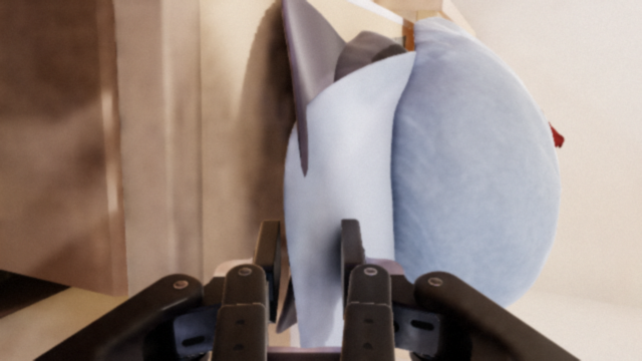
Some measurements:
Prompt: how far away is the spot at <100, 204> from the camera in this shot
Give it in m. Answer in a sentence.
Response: The spot at <100, 204> has a depth from the camera of 0.643 m.

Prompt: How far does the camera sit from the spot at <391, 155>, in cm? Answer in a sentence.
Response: The spot at <391, 155> is at a depth of 21.4 cm.

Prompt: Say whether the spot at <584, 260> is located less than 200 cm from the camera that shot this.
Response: yes

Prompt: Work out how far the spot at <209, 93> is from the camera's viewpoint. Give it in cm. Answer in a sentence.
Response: From where the picture was taken, the spot at <209, 93> is about 17.8 cm away.

